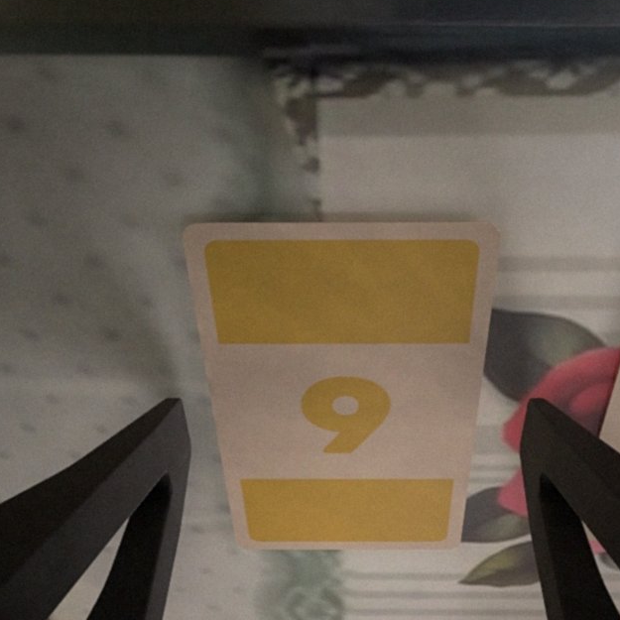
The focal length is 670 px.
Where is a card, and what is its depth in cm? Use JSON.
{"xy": [297, 314], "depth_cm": 12.3}
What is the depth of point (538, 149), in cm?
10.6
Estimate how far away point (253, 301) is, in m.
0.121
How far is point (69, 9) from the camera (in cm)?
10.7
